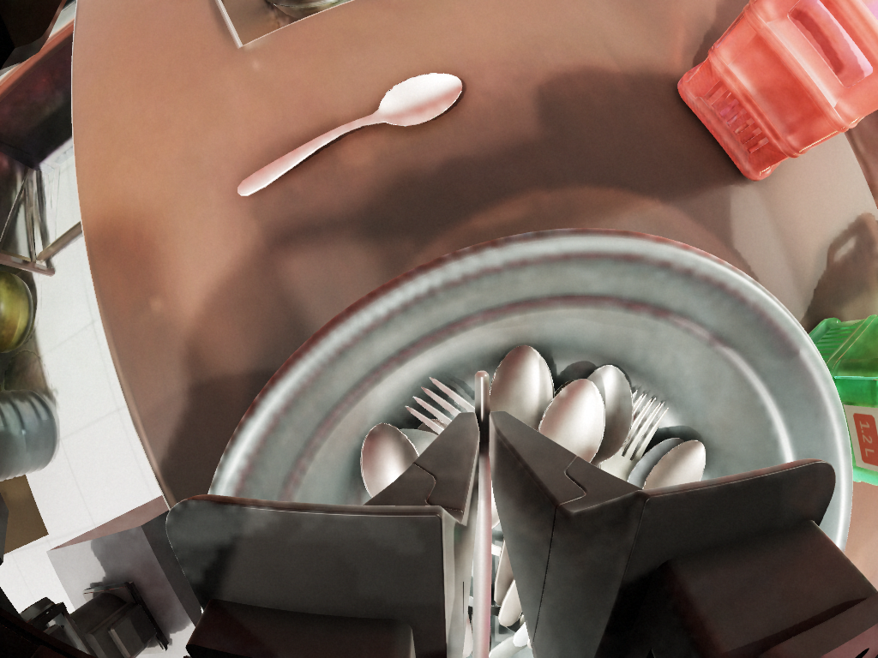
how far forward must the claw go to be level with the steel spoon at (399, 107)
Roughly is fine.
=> Around 19 cm.
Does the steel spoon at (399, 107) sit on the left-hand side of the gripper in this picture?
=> Yes.
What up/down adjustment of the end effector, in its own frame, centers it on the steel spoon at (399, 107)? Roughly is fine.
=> 12 cm up.
